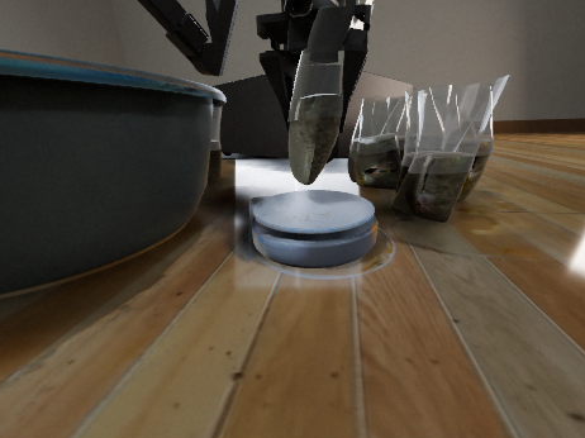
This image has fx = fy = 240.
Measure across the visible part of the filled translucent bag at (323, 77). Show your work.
Physical size: about 4.8 cm
Endpoints: (296, 71), (343, 83)
Size in the image = sqrt((343 - 296)^2 + (83 - 71)^2) = 49 px
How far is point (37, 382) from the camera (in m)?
0.13
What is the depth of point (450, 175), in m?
0.29
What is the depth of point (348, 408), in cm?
11.7
